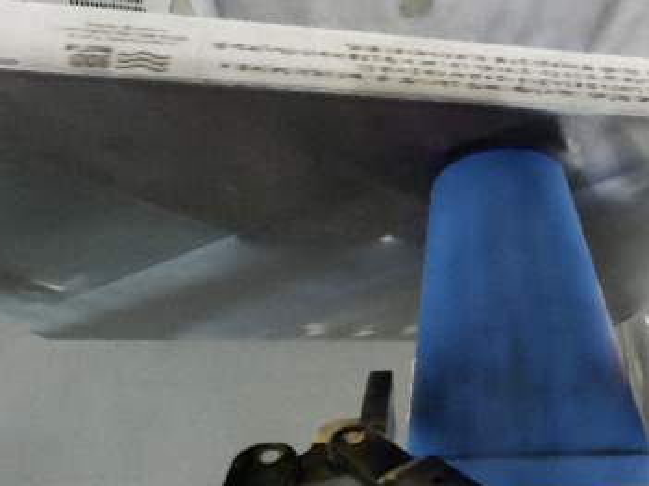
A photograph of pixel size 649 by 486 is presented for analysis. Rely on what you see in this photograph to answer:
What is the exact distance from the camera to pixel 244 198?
0.222 m

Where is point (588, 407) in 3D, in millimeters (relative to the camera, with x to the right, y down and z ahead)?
(74, 46, 119)

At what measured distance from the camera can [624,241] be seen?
23.2 centimetres

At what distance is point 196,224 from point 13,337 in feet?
1.507

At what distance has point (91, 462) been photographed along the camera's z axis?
1.773ft

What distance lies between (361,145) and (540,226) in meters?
0.070

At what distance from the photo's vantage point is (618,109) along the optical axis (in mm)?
154

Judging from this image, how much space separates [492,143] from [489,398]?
9.3 cm

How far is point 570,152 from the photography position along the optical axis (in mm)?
173

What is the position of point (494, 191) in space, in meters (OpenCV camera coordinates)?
(0.061, -0.017, 0.163)

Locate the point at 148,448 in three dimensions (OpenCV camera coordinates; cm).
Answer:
(-17.7, 22.3, 54.4)

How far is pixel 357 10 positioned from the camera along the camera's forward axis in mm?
415

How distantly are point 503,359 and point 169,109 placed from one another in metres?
0.132

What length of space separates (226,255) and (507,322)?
176 mm

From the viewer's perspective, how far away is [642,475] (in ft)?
0.367

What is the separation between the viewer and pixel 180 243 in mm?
266

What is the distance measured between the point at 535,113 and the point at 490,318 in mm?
72

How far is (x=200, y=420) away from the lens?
554 mm
